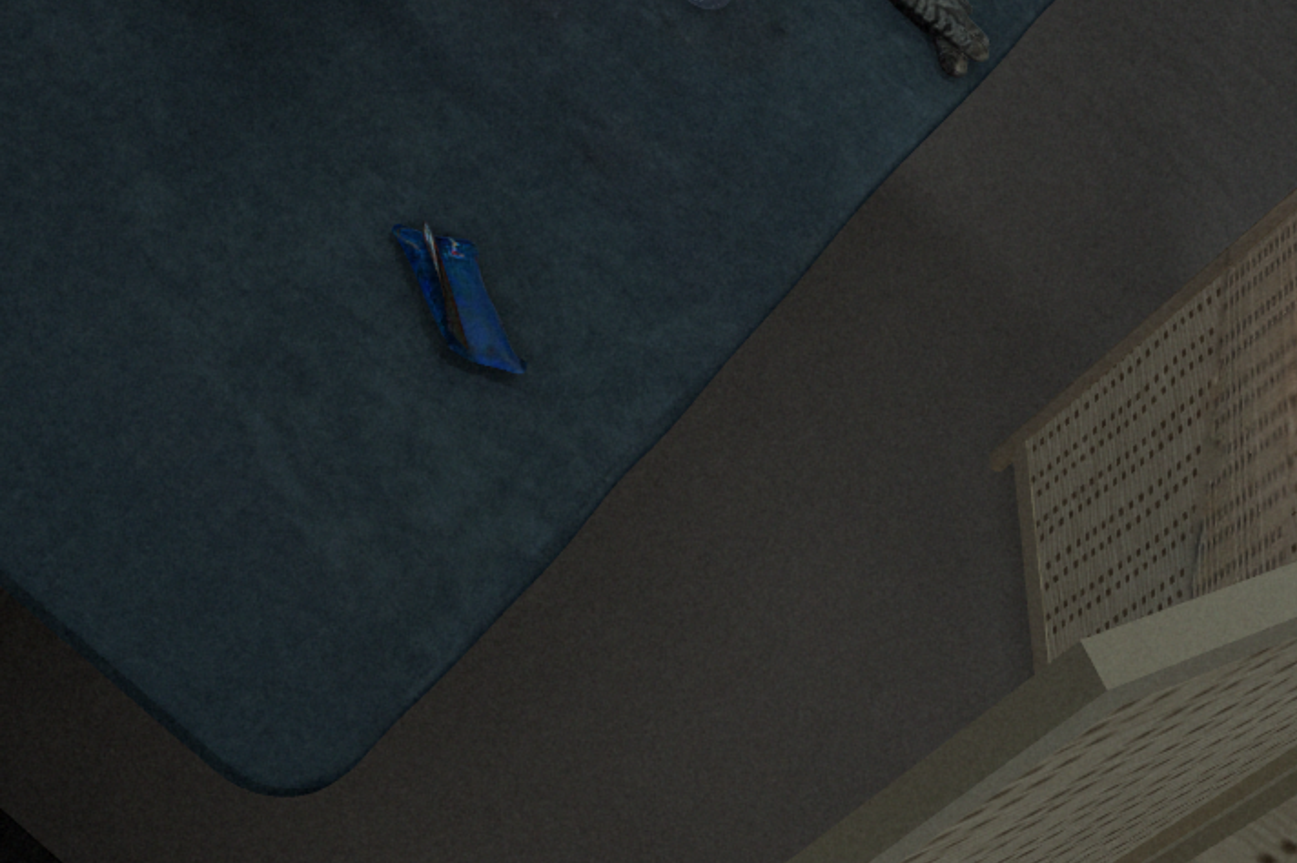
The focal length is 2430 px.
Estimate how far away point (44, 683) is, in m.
2.285
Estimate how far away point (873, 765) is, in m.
2.768
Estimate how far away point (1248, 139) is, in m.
3.734
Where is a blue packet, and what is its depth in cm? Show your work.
Pixel: (472, 317)
Edge pixels: (427, 222), (496, 367)
Apparent span = sqrt((496 - 427)^2 + (367 - 222)^2) = 161 px
Real span ≈ 12.5 cm
Distance from the camera = focal length * real span / apparent span = 2430 * 12.5 / 161 = 188.7 cm
